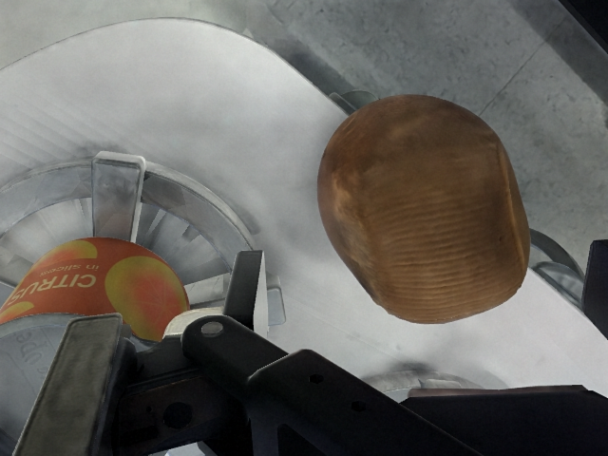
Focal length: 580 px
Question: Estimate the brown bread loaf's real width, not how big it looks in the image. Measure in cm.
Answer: 6.6cm

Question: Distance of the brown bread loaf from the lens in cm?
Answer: 17.7cm

